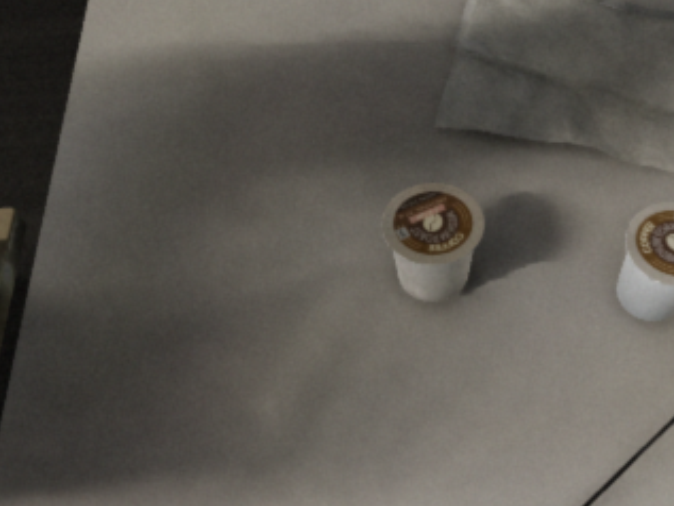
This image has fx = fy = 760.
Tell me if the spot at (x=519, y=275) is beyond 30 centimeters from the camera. Yes.
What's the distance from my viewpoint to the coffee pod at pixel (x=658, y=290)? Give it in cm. Around 34.6 centimeters.
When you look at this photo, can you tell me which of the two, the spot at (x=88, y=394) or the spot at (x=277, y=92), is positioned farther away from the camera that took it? The spot at (x=277, y=92).
